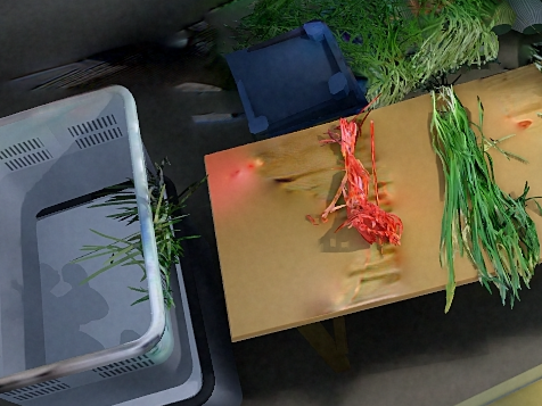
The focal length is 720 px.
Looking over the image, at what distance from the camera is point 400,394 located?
189.7 centimetres

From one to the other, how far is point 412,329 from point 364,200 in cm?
64.0

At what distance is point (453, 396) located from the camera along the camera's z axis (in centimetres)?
185.3

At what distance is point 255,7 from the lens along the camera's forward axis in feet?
8.325

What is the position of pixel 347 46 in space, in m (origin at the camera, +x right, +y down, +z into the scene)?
(0.253, -0.518, 2.348)

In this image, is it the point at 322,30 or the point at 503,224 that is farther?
the point at 322,30

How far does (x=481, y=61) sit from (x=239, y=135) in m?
0.830

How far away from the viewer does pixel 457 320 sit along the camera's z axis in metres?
1.939

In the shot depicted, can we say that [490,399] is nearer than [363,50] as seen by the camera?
Yes

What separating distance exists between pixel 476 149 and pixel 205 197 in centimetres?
111.6

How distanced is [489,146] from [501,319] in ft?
2.048

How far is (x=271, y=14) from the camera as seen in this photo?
252.9 cm

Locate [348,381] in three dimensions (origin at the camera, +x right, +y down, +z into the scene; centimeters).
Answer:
(21.4, 48.9, 195.4)

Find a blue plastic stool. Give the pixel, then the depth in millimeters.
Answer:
(304,82), 1984 millimeters

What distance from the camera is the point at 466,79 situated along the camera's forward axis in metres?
2.284

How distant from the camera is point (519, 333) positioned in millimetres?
1872

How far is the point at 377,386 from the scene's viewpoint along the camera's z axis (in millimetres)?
1925
